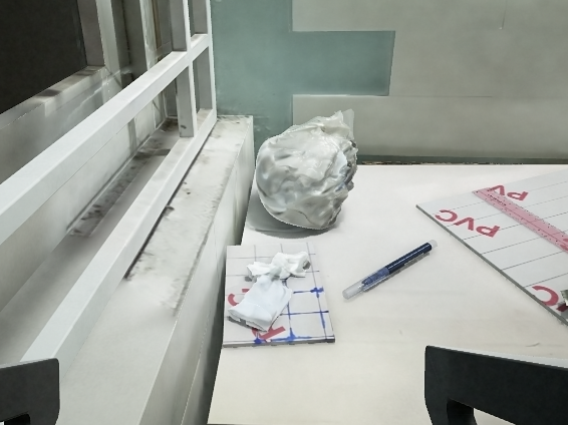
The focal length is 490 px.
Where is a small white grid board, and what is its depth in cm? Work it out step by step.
Pixel: (306, 322)
Edge pixels: (224, 296), (324, 291)
Apparent size = √((324 - 224)² + (296 - 291)²) = 100 px
Real size ≈ 10.0 cm
Distance from the camera = focal length × real size / apparent size = 490 × 10.0 / 100 = 49.0 cm
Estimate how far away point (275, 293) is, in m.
0.49
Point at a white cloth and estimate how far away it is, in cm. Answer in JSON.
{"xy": [251, 313], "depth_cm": 45.7}
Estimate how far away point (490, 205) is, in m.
0.64
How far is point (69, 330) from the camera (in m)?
0.34
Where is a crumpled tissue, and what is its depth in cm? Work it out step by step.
Pixel: (296, 264)
Edge pixels: (247, 268), (310, 265)
Apparent size = √((310 - 247)² + (268 - 265)²) = 63 px
Real size ≈ 7.1 cm
Distance from the camera = focal length × real size / apparent size = 490 × 7.1 / 63 = 55.2 cm
